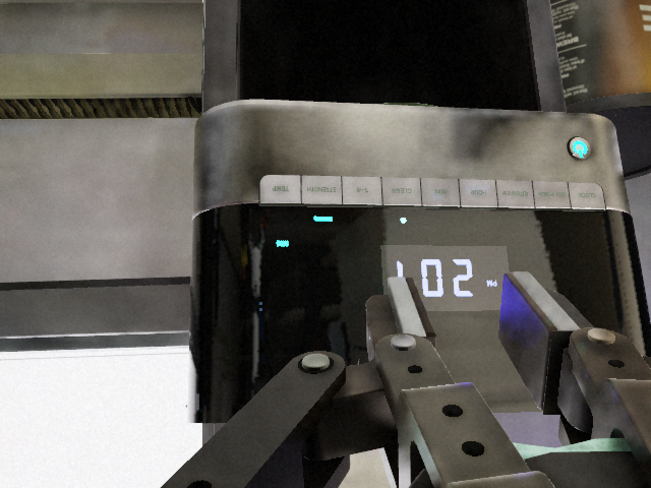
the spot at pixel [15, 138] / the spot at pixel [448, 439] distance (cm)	74.7
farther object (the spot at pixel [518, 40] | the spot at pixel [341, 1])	spot at pixel [341, 1]
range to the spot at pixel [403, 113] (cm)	24.1
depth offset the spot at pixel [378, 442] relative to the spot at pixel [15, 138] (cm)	-58.3
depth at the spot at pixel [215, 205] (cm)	22.7
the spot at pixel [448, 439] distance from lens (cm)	8.3
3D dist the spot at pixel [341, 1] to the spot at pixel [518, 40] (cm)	15.4
